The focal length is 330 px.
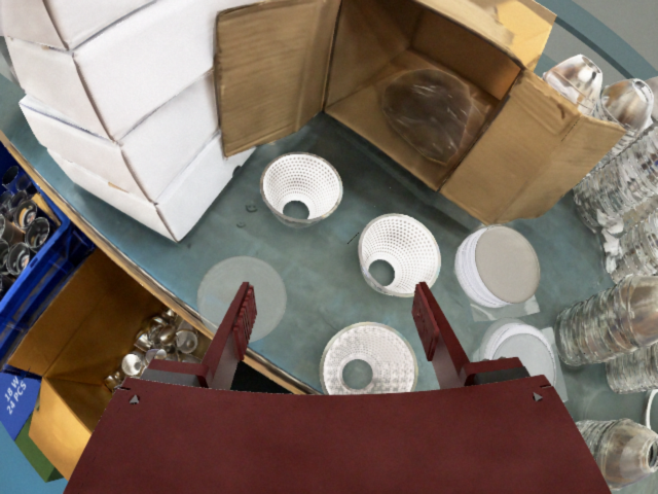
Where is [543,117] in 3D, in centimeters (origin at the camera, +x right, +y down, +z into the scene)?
(17.3, -10.4, 21.3)

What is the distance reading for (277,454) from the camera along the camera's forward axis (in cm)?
8.0

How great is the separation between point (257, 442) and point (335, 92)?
1.278 feet

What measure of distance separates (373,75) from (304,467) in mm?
495

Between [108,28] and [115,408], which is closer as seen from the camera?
[115,408]

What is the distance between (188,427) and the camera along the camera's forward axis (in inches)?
3.37

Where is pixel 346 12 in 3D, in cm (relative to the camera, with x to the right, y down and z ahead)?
(1.8, -23.9, 27.8)

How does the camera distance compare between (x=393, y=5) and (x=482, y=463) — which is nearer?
(x=482, y=463)

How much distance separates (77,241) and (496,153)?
743mm

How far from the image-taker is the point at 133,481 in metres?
0.065

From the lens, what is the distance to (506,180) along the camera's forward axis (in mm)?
279

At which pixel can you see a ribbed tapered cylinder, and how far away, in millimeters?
[613,437], 191 millimeters

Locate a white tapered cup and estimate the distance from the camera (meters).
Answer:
(385, 354), 0.271 meters

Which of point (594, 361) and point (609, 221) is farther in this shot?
point (609, 221)

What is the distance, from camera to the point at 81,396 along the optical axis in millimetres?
675

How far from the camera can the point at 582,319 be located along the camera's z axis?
0.900 feet

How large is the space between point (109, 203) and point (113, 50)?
0.226m

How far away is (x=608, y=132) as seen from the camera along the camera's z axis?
0.215 meters

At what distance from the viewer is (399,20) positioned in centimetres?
39.5
